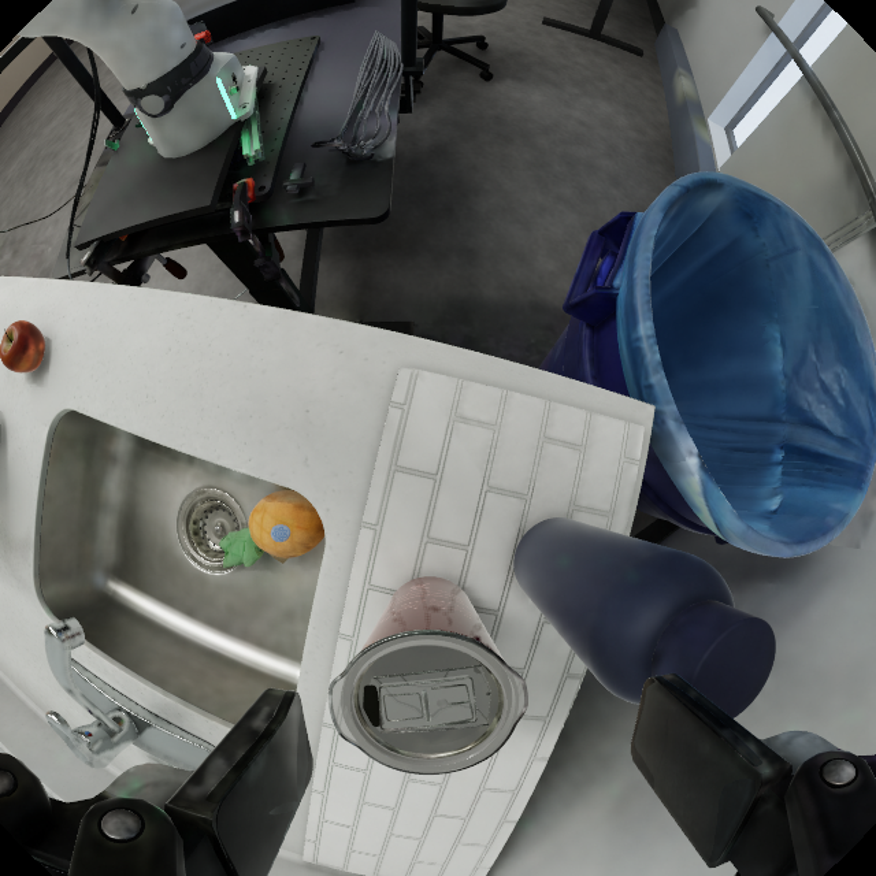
In which lateral direction, left or right, does point (x=743, y=619) sit relative to the gripper?
Right.

Is the robot's tool lined up with the dark blue bottle at (x=613, y=572), allowing 2in of error? Reply YES or NO.
NO.

Distance from the jaw tips to point (x=359, y=581) along the approach axis?
9.5in.

the 3d offset from hand to point (x=646, y=590) in hand frame
Right 2.9in, up 0.1in, forward 2.6in.

The dark blue bottle at (x=613, y=572): still ahead of the fingertips after they advance 6.5in in the direction they face? Reply YES or NO.
NO.

How much more forward travel do the fingers need to be level with point (x=743, y=619)?
1.1in.

In which direction and by how much should the end effector translate sideways to align with point (x=359, y=581)?
Left 2.8in.

